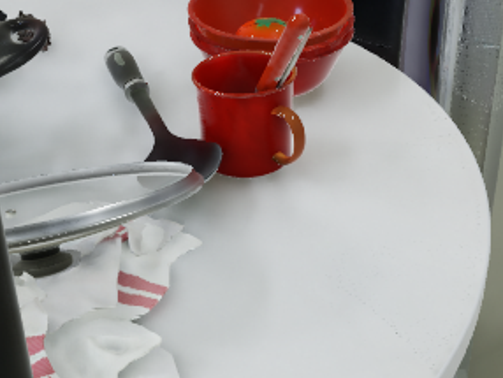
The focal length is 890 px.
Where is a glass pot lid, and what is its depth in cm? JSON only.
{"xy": [72, 211], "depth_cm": 69.4}
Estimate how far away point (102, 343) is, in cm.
56.2
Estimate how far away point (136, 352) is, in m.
0.548
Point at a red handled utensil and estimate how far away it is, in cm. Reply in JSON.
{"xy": [273, 69], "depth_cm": 69.6}
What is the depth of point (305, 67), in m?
0.834
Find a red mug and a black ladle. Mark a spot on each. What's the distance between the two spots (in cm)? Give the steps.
Red mug: pixel (245, 130), depth ≈ 73.0 cm
Black ladle: pixel (197, 148), depth ≈ 76.4 cm
Offset in the image plane ≈ 4.2 cm
Depth offset = 76.4 - 73.0 = 3.4 cm
Distance = sqrt(offset in the image plane^2 + depth offset^2) = sqrt(4.2^2 + 3.4^2) = 5.4 cm
